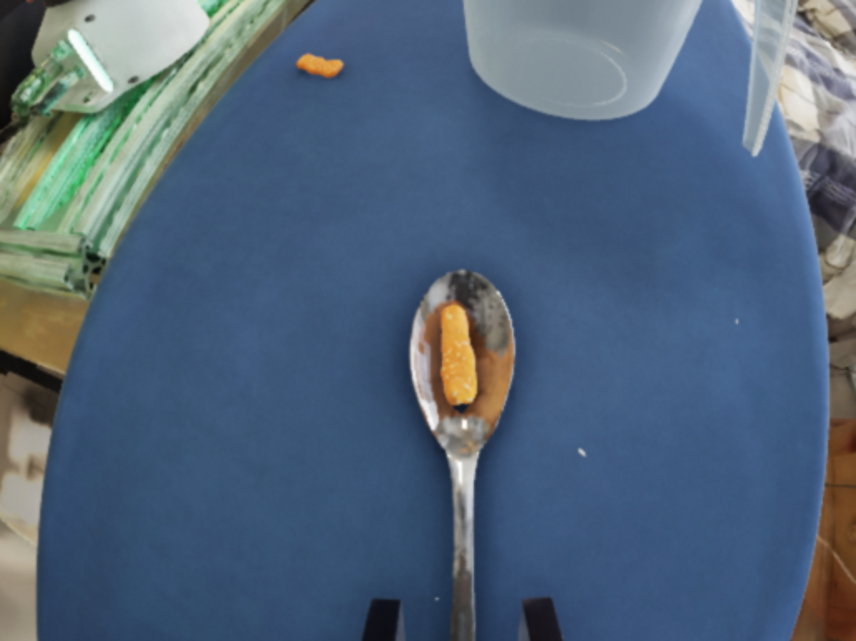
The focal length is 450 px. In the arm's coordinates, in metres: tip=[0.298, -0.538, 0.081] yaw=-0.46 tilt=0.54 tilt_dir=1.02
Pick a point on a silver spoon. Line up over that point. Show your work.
Silver spoon: pixel (462, 462)
Spot straight below the gripper: (458, 609)
Offset right in the image ≈ 0.002 m
Offset up in the image ≈ 0.044 m
Image right, in the arm's axes = (cos(yaw), sin(yaw)) = (cos(-0.46), sin(-0.46)) = (0.896, -0.444)
Image up, in the arm's axes = (-sin(yaw), cos(yaw)) = (0.444, 0.896)
Move = offset right * image right + offset up * image up = 0.002 * (0.896, -0.444) + 0.044 * (0.444, 0.896) = (0.021, 0.039) m
Target = tip + move = (0.298, -0.538) + (0.021, 0.039) = (0.319, -0.499) m
Length of the move = sqrt(0.021^2 + 0.039^2) = 0.044 m
Lined up before moving (within 0.02 m)? 0.044 >= 0.02, so no
